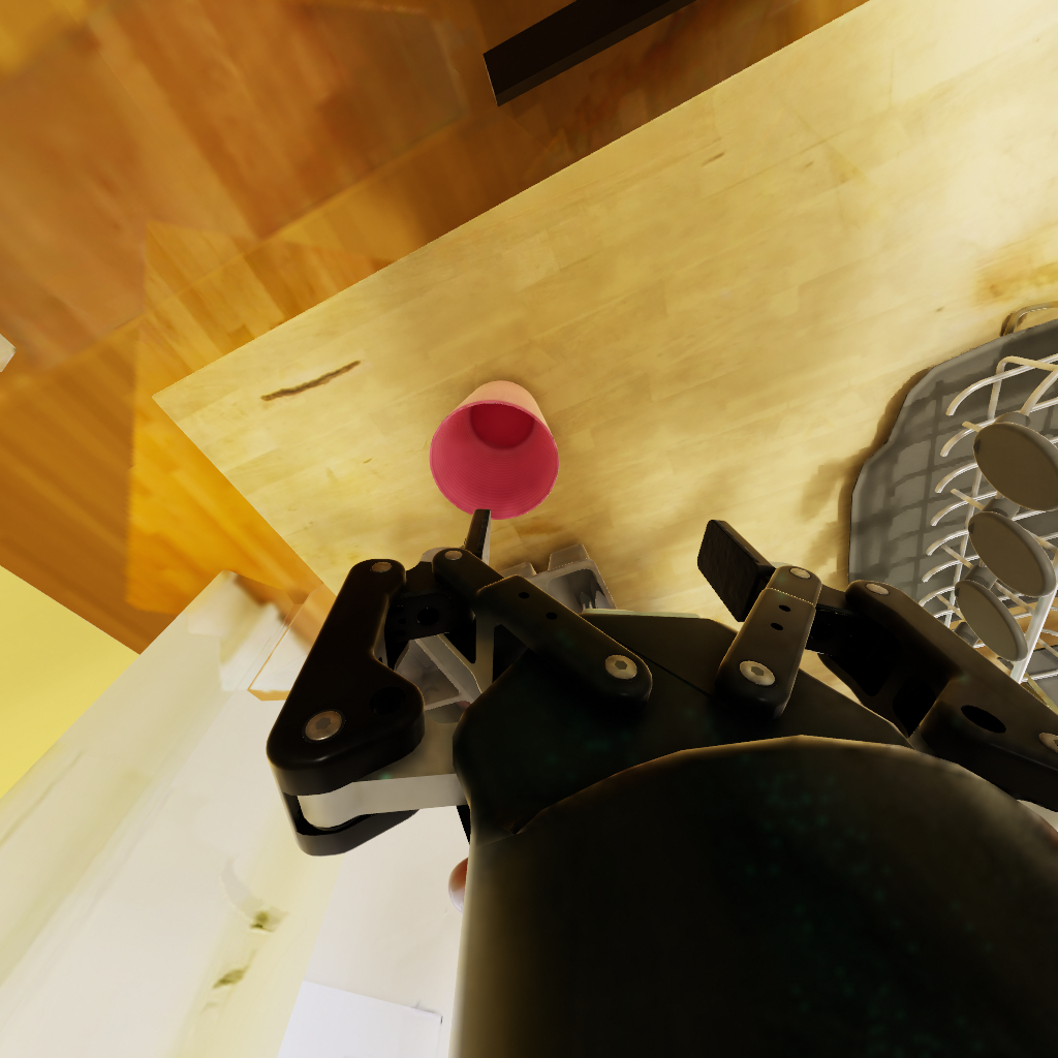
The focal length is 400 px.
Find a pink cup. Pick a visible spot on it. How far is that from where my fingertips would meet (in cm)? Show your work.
Where the fingertips would meet: pixel (593, 521), depth: about 17.2 cm
Pink cup: pixel (470, 448), depth: about 29.9 cm
Ahead = object depth - fingertip depth = 29.9 - 17.2 = 12.7 cm
Right of the fingertips: about -7.0 cm
Down from the fingertips: about -5.6 cm
Total distance = sqrt(ahead^2 + right^2 + down^2) = sqrt(12.7^2 + (-7.0)^2 + (-5.6)^2) = 15.5 cm
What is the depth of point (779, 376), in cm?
29.1
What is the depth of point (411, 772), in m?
0.067
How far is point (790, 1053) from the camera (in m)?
0.024
